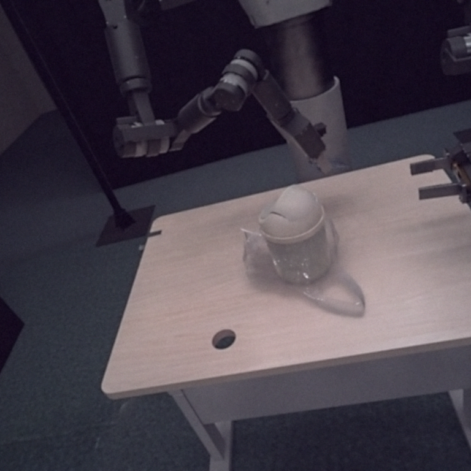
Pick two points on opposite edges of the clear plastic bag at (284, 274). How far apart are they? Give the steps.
Real size: about 19.1 cm
Edge pixels: (250, 281), (340, 265)
Size in the image = sqrt((340 - 250)^2 + (281 - 265)^2) = 91 px
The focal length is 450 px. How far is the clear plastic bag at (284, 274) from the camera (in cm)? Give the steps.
Depth = focal length * real size / size in the image = 450 * 19.1 / 91 = 94.5 cm
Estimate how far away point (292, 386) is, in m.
1.112
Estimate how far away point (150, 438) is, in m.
1.494
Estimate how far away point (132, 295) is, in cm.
107.8
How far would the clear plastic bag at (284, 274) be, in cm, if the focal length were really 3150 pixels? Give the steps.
Depth = focal length * real size / size in the image = 3150 * 19.1 / 91 = 661.2 cm
